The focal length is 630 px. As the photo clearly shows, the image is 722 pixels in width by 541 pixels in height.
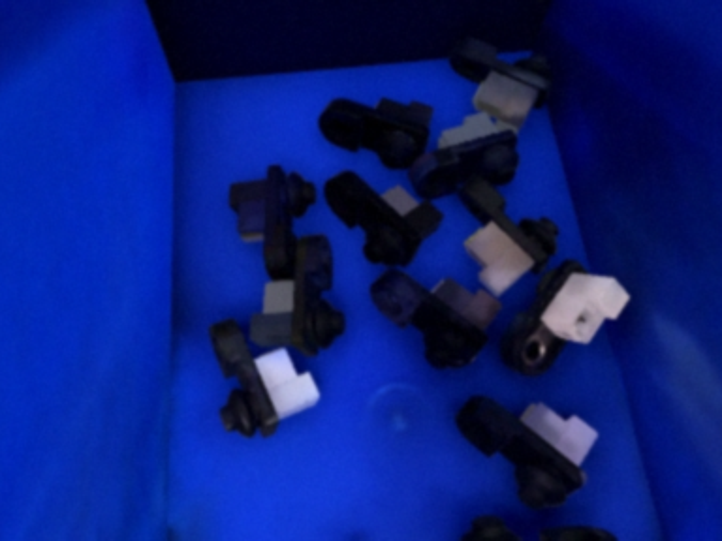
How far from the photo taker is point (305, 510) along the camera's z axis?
0.729ft

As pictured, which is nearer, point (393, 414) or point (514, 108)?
point (393, 414)

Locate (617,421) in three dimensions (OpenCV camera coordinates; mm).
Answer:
(94, 56, 235)

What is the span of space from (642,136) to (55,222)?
178 mm

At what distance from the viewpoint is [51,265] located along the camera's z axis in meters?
0.143

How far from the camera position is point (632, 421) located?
235 millimetres

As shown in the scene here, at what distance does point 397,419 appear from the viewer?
235mm

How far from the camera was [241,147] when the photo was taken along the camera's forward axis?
27.9cm

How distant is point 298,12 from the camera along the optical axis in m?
0.262

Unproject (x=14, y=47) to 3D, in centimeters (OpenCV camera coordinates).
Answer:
(-7.4, -4.7, 13.1)

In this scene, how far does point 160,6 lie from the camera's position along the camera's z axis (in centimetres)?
25.1

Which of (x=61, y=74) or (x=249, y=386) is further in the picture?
(x=249, y=386)

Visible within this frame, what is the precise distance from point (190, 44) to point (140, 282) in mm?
119

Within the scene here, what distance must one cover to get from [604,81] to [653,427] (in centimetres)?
12.3

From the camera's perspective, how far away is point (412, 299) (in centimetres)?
23.0

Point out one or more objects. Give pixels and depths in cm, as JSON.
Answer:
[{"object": "black white component", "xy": [570, 301], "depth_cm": 22.8}, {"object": "assembly", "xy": [427, 177], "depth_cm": 25.4}]

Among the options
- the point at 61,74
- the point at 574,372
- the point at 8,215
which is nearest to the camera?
the point at 8,215

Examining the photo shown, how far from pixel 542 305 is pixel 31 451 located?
0.559 ft
